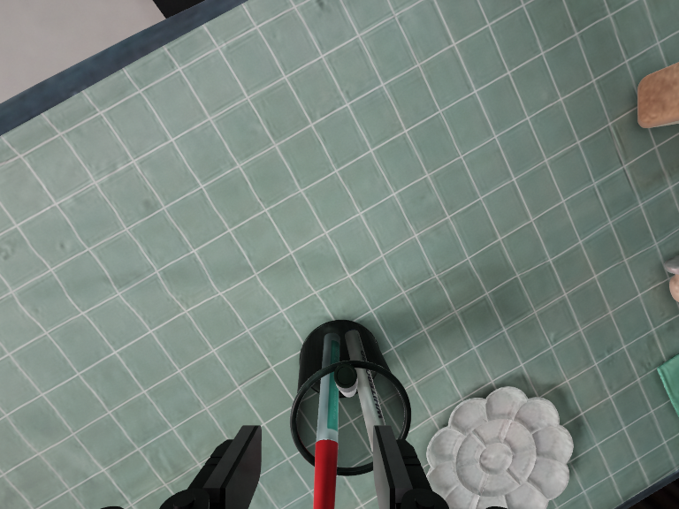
Operator: left or right to line up w/ the surface at (540, 422)?
Robot: Right.
Operator: Tell me the horizontal and vertical moves to align the end effector with the surface at (545, 473).
Robot: Right 0.254 m and down 0.171 m.
Operator: Horizontal and vertical move so the jaws point at the surface at (31, 107)?
Robot: Left 0.255 m and up 0.210 m.
Operator: By how much should the gripper move forward to bring its tips level with the surface at (540, 422)?
Robot: Approx. 0.230 m.
